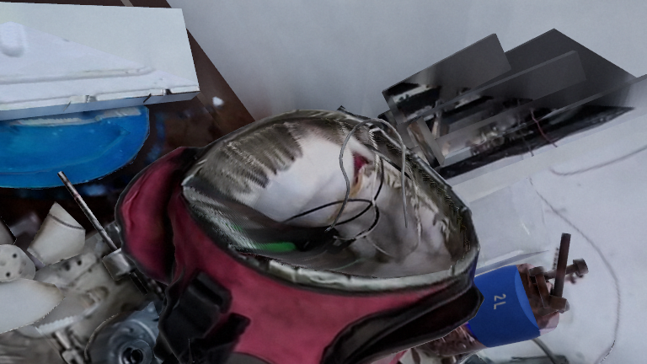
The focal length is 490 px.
Input: How far away from the viewer does the bag at (382, 263) sit?
Output: Its depth is about 23.7 inches.
Input: Give me the depth of pixel (189, 190).
Output: It's 16.6 inches away.
Input: Range to the white lid at (78, 72)?
Output: It's roughly 22.0 inches from the lens.
Input: Camera-wise, pixel (148, 213) or pixel (172, 60), which is closer?
Output: Pixel (148, 213), it seems.
